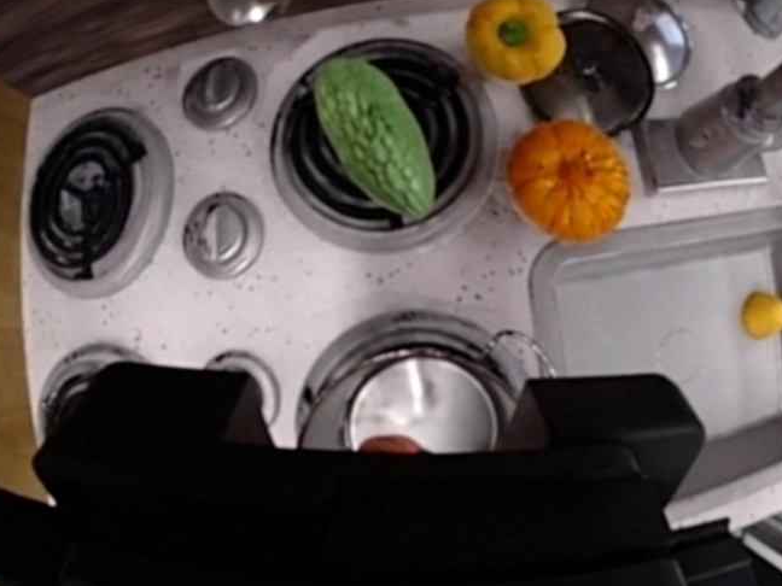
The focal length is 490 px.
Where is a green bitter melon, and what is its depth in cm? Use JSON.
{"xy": [390, 152], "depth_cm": 20.9}
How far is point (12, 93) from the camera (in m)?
0.28
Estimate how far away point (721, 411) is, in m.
0.30
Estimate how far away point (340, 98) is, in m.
0.21
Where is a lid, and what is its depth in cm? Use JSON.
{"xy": [663, 28], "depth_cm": 25.4}
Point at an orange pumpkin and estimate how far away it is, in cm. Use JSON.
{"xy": [591, 191], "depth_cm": 21.1}
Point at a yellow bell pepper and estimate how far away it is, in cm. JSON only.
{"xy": [520, 52], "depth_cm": 20.7}
